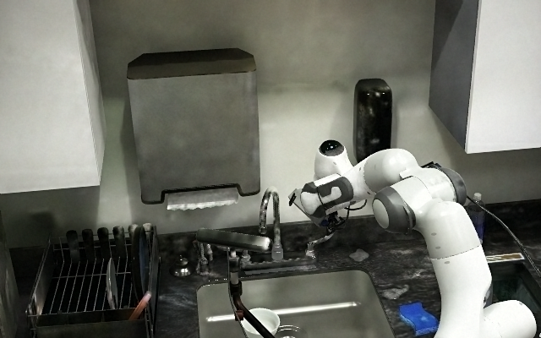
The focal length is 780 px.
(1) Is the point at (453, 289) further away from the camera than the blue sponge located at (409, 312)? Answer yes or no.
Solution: no
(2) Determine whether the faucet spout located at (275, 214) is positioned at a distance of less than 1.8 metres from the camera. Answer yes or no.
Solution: no
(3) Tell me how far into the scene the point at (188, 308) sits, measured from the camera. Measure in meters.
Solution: 2.26 metres
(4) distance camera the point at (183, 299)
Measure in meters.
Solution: 2.30 metres
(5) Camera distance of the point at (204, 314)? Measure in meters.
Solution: 2.42 metres
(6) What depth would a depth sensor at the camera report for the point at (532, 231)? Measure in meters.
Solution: 2.57 metres
